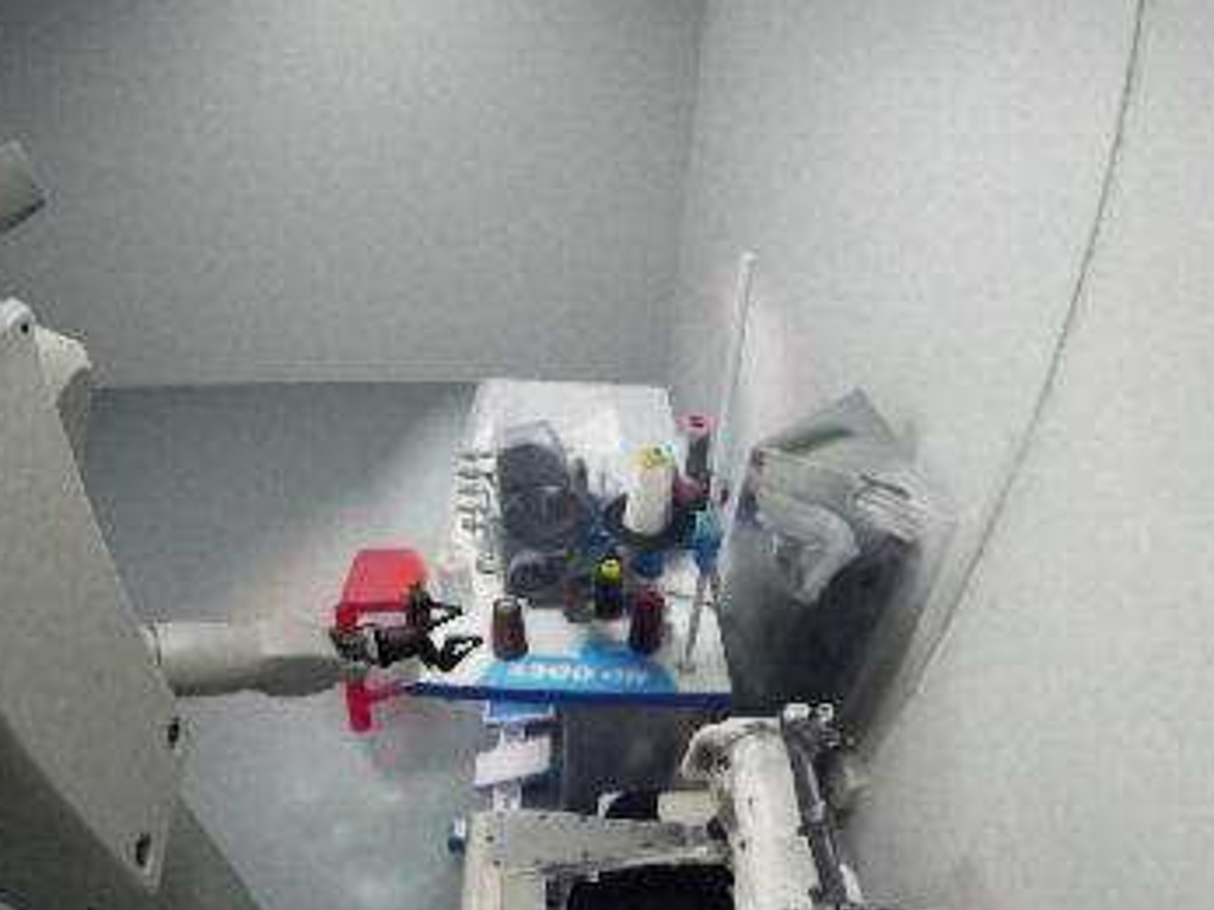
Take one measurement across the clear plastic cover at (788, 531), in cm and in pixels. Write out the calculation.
True size ≈ 17.6 cm
Edges: (756, 502), (834, 573)
Size in pixels = sqrt((834 - 756)^2 + (573 - 502)^2) = 105 px
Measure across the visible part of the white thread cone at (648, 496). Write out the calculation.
True size ≈ 12.1 cm
Edges: (648, 448), (648, 531)
Size in pixels = 531 - 448 = 83 px
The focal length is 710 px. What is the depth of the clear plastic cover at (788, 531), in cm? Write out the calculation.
Distance from the camera = focal length * true size / size in pixels = 710 * 17.6 / 105 = 119.0 cm
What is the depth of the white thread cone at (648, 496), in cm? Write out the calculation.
Distance from the camera = focal length * true size / size in pixels = 710 * 12.1 / 83 = 103.5 cm
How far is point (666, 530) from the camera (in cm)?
102.4
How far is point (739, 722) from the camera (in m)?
0.78
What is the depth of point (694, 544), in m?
1.06
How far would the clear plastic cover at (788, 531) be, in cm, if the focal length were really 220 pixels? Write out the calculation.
Distance from the camera = focal length * true size / size in pixels = 220 * 17.6 / 105 = 36.9 cm
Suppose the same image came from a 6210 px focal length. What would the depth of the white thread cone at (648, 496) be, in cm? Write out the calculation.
Distance from the camera = focal length * true size / size in pixels = 6210 * 12.1 / 83 = 905.3 cm
